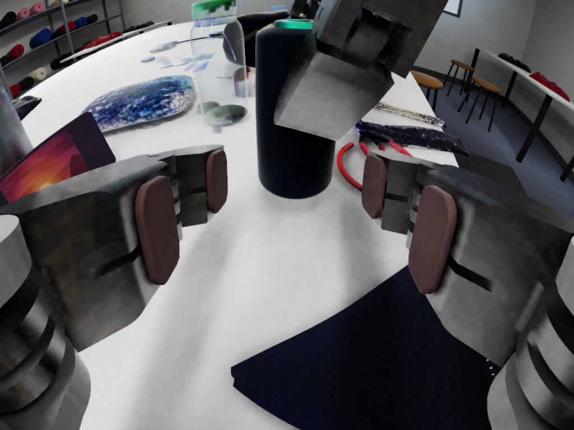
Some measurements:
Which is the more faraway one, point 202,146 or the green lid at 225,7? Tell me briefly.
The green lid at 225,7 is the farther one.
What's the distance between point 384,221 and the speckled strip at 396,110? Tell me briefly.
It comes to 325 mm.
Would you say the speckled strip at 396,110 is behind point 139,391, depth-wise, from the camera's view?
Yes
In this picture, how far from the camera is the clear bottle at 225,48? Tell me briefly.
I'd say 242 mm.
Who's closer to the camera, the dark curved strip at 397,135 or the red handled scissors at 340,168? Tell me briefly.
Pretty sure it's the red handled scissors.
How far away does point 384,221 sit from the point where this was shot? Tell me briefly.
Somewhere near 114 mm.
